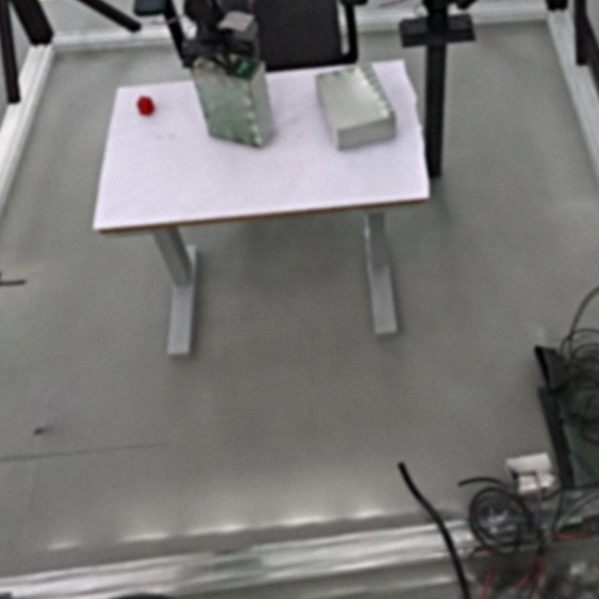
(1) For my depth test, please say which of the spot at pixel (167, 16) and the spot at pixel (192, 171) is the farther object.
Solution: The spot at pixel (167, 16)
(2) Depth estimate for the grey-green box located at (235, 116), please. Measure in m.
Solution: 1.80 metres
(3) Tell me whether the spot at pixel (281, 41) is closer to the camera than the spot at pixel (192, 108). Yes or no?
Solution: No
(4) Check if the spot at pixel (270, 113) is closer to camera than the spot at pixel (174, 238). Yes or no?
Solution: Yes
(5) i need the depth for the spot at pixel (184, 290)
Measure in m.
Solution: 2.33 metres
(6) Distance between the spot at pixel (192, 171) and the grey-green box located at (235, 116) please
Measure in m.
Solution: 0.17 metres
(7) What's the as-the-crow-flies distance from the spot at pixel (270, 113) to the spot at pixel (174, 238)? Measure in m.
Solution: 0.53 metres
